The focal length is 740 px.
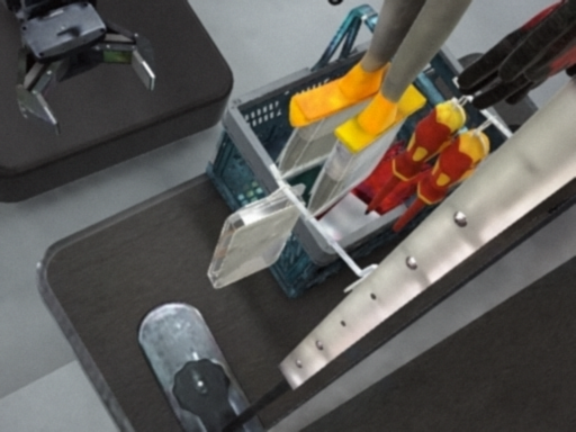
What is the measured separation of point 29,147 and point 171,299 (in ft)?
2.391

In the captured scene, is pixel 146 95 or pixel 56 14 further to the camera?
pixel 146 95

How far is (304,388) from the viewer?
2.775ft

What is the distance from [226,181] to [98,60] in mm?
210

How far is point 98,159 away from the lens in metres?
1.537

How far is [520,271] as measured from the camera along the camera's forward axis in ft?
0.848

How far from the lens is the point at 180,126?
1614 millimetres

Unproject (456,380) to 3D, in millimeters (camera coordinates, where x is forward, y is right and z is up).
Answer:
(899, 204, -200)

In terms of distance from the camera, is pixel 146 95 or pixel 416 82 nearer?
pixel 416 82

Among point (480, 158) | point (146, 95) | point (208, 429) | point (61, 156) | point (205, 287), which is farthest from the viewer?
point (146, 95)

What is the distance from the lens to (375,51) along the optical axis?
0.368 metres

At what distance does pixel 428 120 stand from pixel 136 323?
16.08 inches

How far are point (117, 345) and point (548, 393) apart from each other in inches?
20.84

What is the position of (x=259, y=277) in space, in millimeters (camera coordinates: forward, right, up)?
(889, -34, -73)

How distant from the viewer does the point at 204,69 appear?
1.619 metres

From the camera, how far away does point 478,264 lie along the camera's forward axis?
0.978 metres

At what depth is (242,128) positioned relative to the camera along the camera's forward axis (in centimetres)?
79.0
